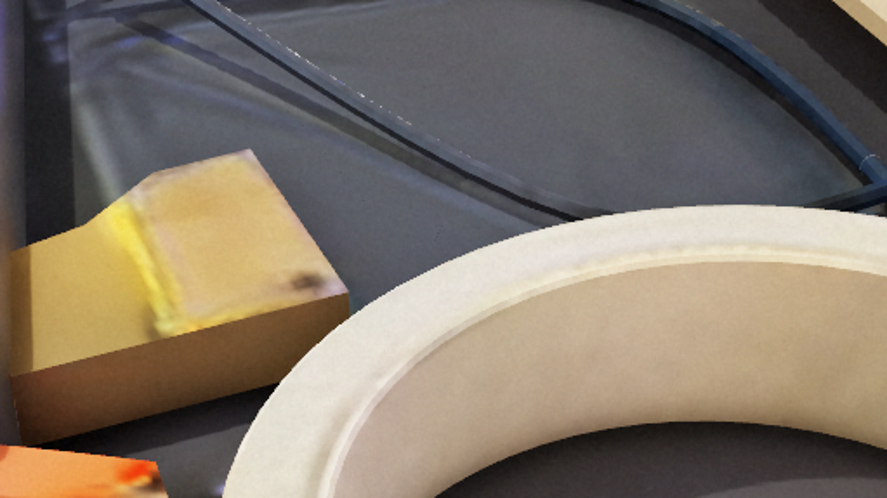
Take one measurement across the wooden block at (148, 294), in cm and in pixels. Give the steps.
Physical size ≈ 3.7 cm
Edges: (10, 330), (320, 250)
Size in pixels = sqrt((320 - 10)^2 + (330 - 250)^2) = 320 px
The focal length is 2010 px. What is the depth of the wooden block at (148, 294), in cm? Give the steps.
Depth = focal length * physical size / size in pixels = 2010 * 3.7 / 320 = 23.2 cm
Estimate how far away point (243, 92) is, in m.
0.28
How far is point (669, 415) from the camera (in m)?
0.22
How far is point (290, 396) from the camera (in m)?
0.19
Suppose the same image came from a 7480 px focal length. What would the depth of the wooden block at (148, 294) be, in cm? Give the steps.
Depth = focal length * physical size / size in pixels = 7480 * 3.7 / 320 = 86.5 cm
